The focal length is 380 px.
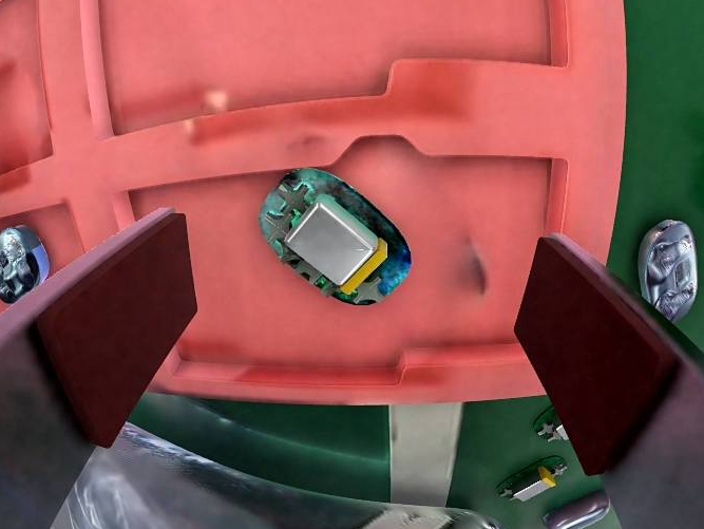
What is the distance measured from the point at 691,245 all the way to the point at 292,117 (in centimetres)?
18.2

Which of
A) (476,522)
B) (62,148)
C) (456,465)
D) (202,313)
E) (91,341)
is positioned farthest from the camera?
(456,465)

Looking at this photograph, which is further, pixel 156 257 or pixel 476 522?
pixel 476 522

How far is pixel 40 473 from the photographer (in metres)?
0.031

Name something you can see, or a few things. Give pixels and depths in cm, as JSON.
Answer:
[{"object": "circuit board", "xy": [350, 229], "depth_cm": 11.2}, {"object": "closed glossy case", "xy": [559, 522], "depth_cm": 23.3}, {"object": "inner tray", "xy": [16, 269], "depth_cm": 13.5}]

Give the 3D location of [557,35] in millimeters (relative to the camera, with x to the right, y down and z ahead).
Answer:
(60, -68, 86)

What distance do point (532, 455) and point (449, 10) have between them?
0.246 metres

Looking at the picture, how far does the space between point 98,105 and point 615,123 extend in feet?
0.555

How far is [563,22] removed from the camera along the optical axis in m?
0.081

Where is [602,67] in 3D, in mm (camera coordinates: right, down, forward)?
(72, -58, 83)

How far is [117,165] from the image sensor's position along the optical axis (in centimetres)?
10.9

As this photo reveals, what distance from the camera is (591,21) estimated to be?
0.078 m

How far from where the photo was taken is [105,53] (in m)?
0.102

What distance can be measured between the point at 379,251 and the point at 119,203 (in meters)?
0.095

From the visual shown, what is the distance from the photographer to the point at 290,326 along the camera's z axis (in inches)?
5.69

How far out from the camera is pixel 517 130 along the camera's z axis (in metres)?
0.095

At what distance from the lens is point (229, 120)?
0.332 feet
